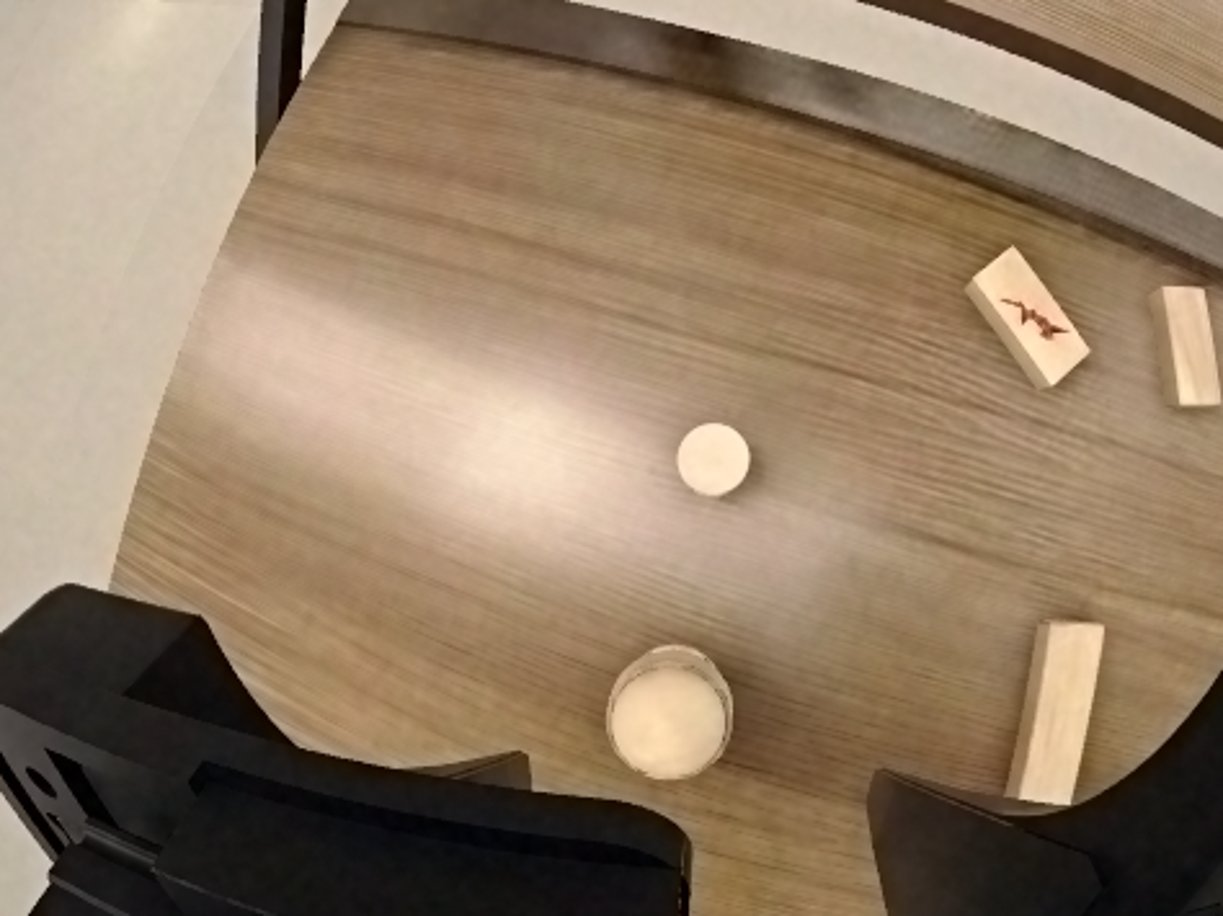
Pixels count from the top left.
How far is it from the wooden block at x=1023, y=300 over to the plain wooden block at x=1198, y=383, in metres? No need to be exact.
Roughly 0.11 metres
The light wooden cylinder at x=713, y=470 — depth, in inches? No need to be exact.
Roughly 12 inches
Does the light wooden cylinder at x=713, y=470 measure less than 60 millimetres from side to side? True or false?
True
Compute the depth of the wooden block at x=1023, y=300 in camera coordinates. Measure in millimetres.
Roughly 314 millimetres
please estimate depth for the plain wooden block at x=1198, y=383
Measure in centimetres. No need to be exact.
Roughly 30 centimetres
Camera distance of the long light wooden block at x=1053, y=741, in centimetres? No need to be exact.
Roughly 28 centimetres
